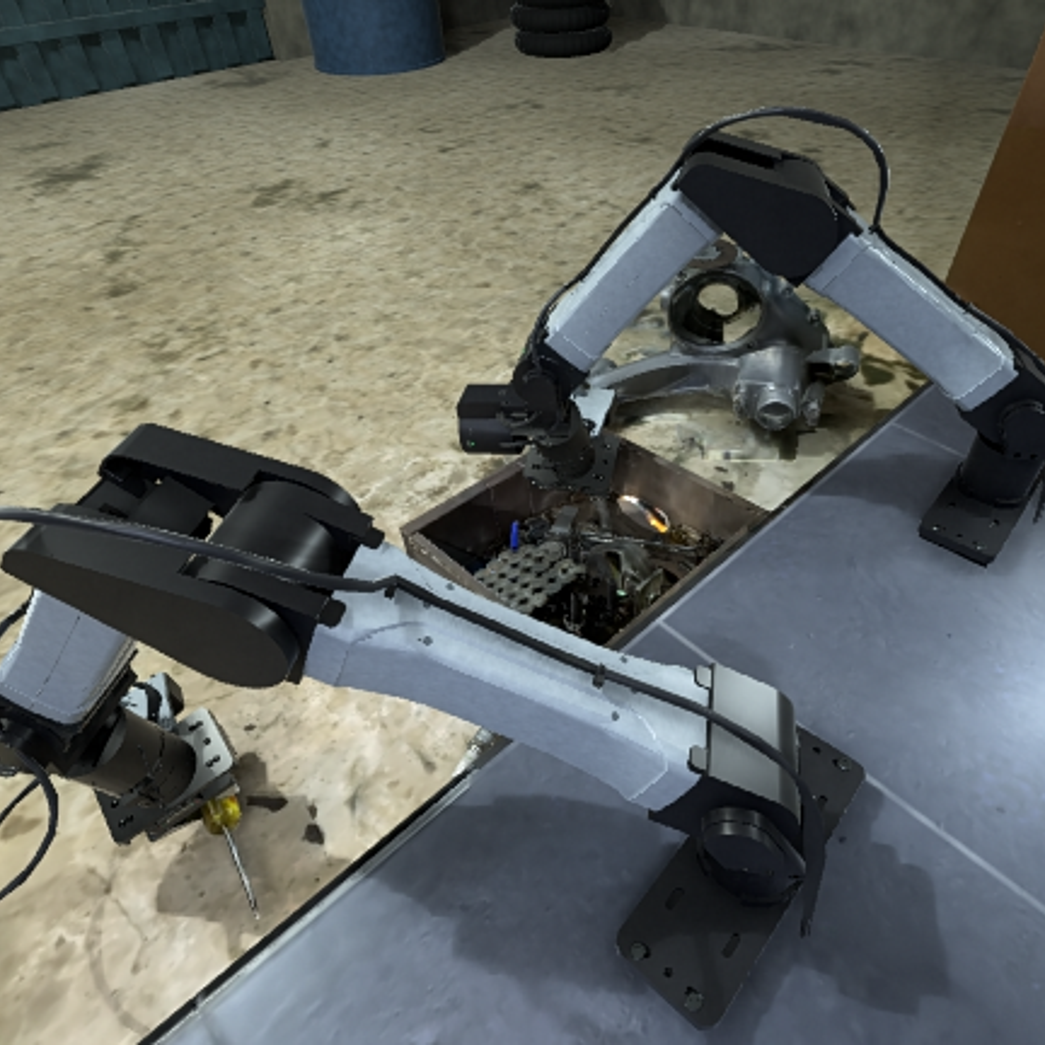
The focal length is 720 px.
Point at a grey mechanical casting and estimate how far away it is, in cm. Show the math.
Position in the image: (760, 380)
Endpoints: (660, 307), (788, 423)
Size in the image = sqrt((788 - 660)**2 + (423 - 307)**2) = 173 px
Physical size ~ 25.2 cm
Depth = focal length * physical size / size in the image = 720 * 25.2 / 173 = 104.9 cm
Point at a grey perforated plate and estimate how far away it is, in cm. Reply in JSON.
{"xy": [518, 559], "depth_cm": 83.9}
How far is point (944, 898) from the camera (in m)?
0.459
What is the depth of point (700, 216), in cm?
55.2
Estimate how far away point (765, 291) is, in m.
0.996
